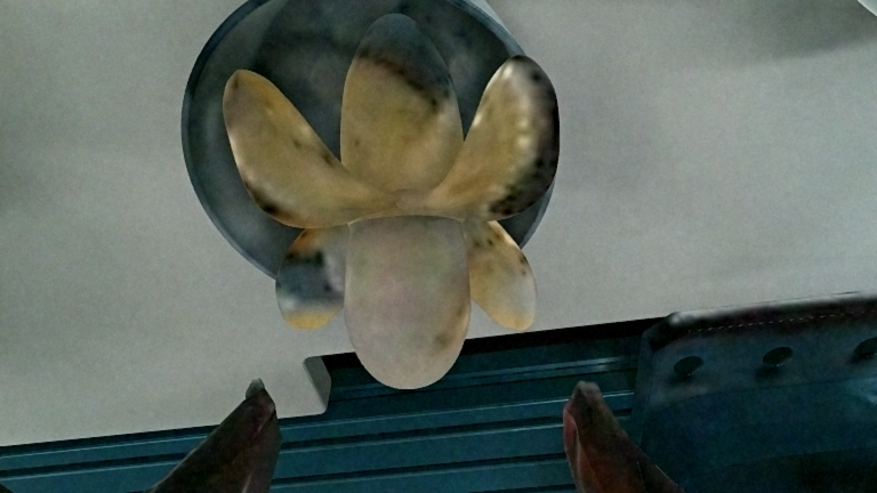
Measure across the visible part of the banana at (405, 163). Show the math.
Real size ≈ 10.1 cm
Edges: (366, 30), (461, 347)
Size in pixels = √((461 − 366)² + (347 − 30)²) = 331 px
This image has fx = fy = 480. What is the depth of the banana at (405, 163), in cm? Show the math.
Distance = focal length × real size / size in pixels = 480 × 10.1 / 331 = 14.6 cm
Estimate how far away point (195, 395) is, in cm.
29.6
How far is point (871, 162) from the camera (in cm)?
20.3
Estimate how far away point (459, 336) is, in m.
0.14
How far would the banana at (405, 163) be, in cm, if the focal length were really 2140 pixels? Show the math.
Distance = focal length × real size / size in pixels = 2140 × 10.1 / 331 = 65.3 cm
